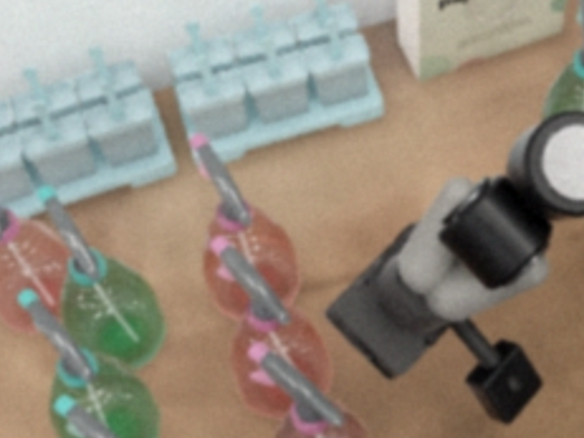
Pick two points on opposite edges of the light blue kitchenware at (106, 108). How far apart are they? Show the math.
Real size ≈ 6.3 cm
Endpoints: (83, 116), (146, 96)
Apparent size = √((146 − 83)² + (116 − 96)²) = 66 px
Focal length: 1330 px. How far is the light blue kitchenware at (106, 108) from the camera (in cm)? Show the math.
Depth = focal length × real size ÷ apparent size = 1330 × 6.3 ÷ 66 = 127.0 cm
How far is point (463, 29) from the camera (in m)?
1.35
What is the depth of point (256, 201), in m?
1.33
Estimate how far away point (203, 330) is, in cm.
124.8
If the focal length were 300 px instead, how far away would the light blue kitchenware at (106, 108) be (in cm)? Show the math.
Depth = focal length × real size ÷ apparent size = 300 × 6.3 ÷ 66 = 28.6 cm
